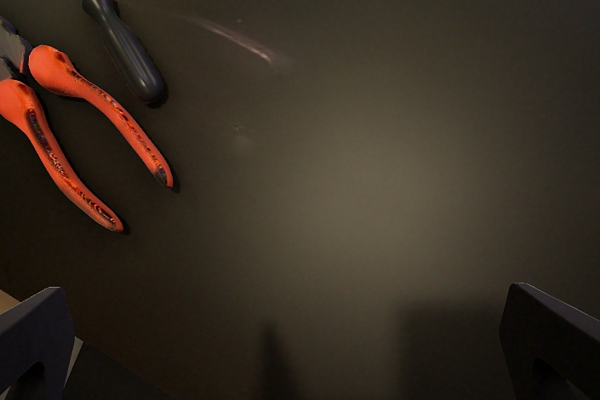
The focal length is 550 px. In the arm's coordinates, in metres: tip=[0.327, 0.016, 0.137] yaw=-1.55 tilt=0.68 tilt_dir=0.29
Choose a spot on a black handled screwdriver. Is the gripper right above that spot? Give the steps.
Black handled screwdriver: at (101, 2)
Going straight down, the gripper lands at: (350, 281)
Error right in the picture: about -0.129 m
Error up in the picture: about 0.152 m
Picture right, in the arm's axes = (cos(yaw), sin(yaw)) = (cos(-1.55), sin(-1.55)) = (0.021, -1.000)
Picture up, in the arm's axes = (-sin(yaw), cos(yaw)) = (1.000, 0.021)
Move = error right * picture right + error up * picture up = -0.129 * (0.021, -1.000) + 0.152 * (1.000, 0.021) = (0.149, 0.132) m
Goal = tip + move = (0.327, 0.016) + (0.149, 0.132) = (0.476, 0.148) m
Distance to move = sqrt(0.149^2 + 0.132^2) = 0.199 m
Lined up (within 0.02 m)? 0.199 >= 0.02, so no
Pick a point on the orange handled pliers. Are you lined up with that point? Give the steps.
Orange handled pliers: at (12, 104)
Going straight down, the gripper lands at: (350, 281)
Error right in the picture: about -0.180 m
Error up in the picture: about 0.098 m
Picture right, in the arm's axes = (cos(yaw), sin(yaw)) = (cos(-1.55), sin(-1.55)) = (0.021, -1.000)
Picture up, in the arm's axes = (-sin(yaw), cos(yaw)) = (1.000, 0.021)
Move = error right * picture right + error up * picture up = -0.180 * (0.021, -1.000) + 0.098 * (1.000, 0.021) = (0.094, 0.182) m
Goal = tip + move = (0.327, 0.016) + (0.094, 0.182) = (0.421, 0.198) m
Distance to move = sqrt(0.094^2 + 0.182^2) = 0.205 m
Lined up (within 0.02 m)? 0.205 >= 0.02, so no
